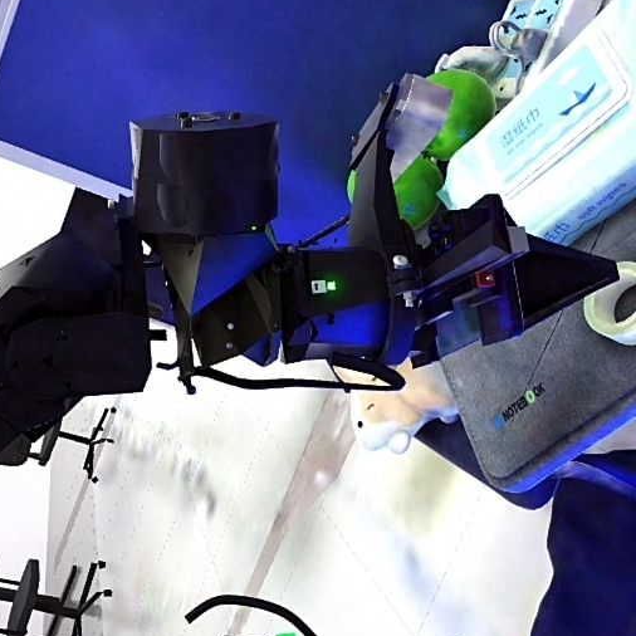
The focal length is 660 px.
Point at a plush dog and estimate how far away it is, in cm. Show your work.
Pixel: (390, 430)
Endpoints: (352, 421), (423, 423)
Apparent span = √((423 - 352)² + (423 - 421)²) = 71 px
Actual span ≈ 10.5 cm
Depth = focal length × actual span / apparent span = 660 × 10.5 / 71 = 97.6 cm
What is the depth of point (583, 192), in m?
0.422
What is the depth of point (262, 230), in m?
0.275
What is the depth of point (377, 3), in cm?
60.8
